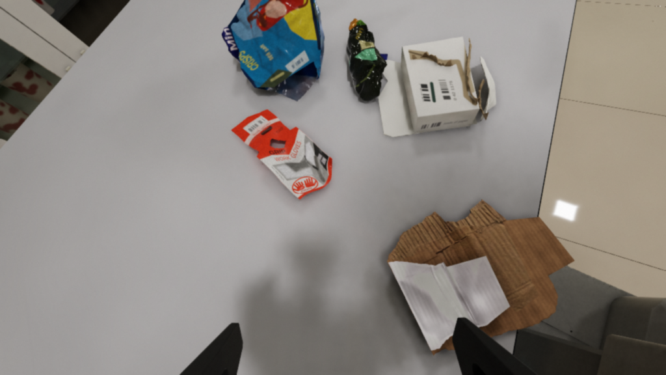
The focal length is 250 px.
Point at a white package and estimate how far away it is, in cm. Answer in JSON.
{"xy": [419, 106], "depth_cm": 26.3}
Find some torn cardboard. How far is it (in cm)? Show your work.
Position in the image: (451, 268)
Opposite edges: (408, 305), (554, 234)
Size in the image = sqrt((554 - 408)^2 + (305 - 234)^2) = 162 px
True size: about 14.5 cm
Distance = focal length * true size / size in the image = 250 * 14.5 / 162 = 22.4 cm
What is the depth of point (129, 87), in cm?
41.9
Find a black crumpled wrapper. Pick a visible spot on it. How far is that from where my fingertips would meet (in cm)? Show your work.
Where the fingertips would meet: at (347, 329), depth: about 10.5 cm
Black crumpled wrapper: at (371, 75), depth: about 29.4 cm
Forward = object depth - fingertip depth = 29.4 - 10.5 = 18.9 cm
Right of the fingertips: about 3.8 cm
Down from the fingertips: about -19.0 cm
Straight-line distance = sqrt(forward^2 + right^2 + down^2) = sqrt(18.9^2 + 3.8^2 + (-19.0)^2) = 27.1 cm
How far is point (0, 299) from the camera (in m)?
0.31
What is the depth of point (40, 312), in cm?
29.7
